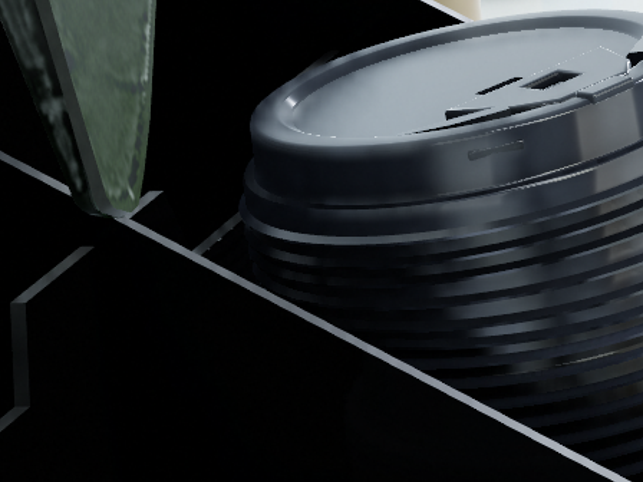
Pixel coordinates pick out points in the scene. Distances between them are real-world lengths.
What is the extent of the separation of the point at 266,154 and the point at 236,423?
0.174 ft

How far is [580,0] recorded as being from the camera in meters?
1.104

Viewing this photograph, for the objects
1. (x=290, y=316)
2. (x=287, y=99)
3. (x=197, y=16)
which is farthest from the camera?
(x=197, y=16)

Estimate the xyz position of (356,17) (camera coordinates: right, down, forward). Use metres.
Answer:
(0.007, -0.046, 0.626)

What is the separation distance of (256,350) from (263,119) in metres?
0.058

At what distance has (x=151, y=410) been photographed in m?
0.526

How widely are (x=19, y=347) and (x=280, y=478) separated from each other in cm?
5.5

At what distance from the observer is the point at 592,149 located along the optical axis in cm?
52.3

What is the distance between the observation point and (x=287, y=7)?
631 mm

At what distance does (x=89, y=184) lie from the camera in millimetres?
430

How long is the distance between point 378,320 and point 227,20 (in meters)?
0.125

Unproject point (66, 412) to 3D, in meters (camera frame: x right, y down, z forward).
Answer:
(-0.042, 0.028, 0.506)

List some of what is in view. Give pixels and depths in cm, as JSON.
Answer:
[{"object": "black lid", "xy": [378, 122], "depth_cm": 54.3}]

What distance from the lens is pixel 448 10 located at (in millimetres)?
620

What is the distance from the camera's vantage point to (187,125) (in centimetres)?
64.8

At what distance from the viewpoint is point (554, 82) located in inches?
21.33

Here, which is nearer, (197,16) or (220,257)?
(220,257)

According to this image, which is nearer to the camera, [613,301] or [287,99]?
[613,301]
